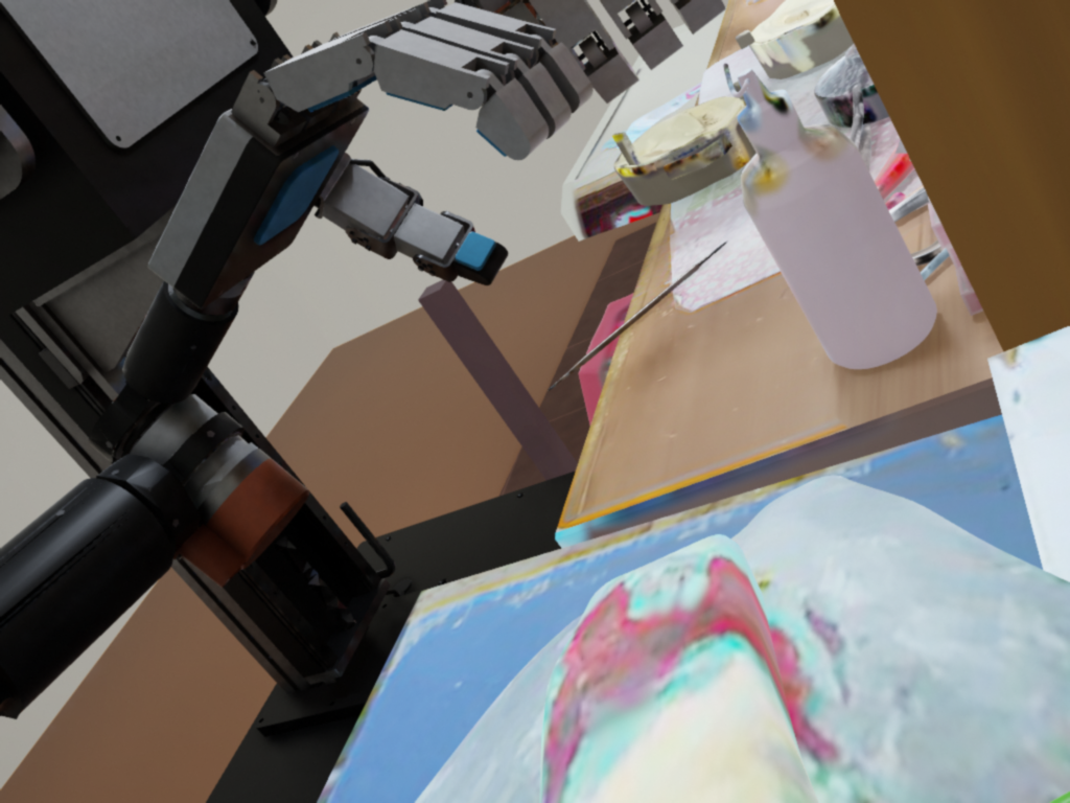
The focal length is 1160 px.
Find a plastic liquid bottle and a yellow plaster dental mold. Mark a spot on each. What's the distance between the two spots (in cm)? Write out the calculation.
Plastic liquid bottle: pixel (840, 274), depth ≈ 45.0 cm
Yellow plaster dental mold: pixel (673, 158), depth ≈ 75.6 cm
Difference in the image plane ≈ 11.3 cm
Depth difference = 75.6 - 45.0 = 30.6 cm
Straight-line distance = √(difference in the image plane² + depth difference²) = √(11.3² + 30.6²) = 32.6 cm
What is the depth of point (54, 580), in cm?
64.8
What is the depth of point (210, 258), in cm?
62.0
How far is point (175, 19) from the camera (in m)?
0.945
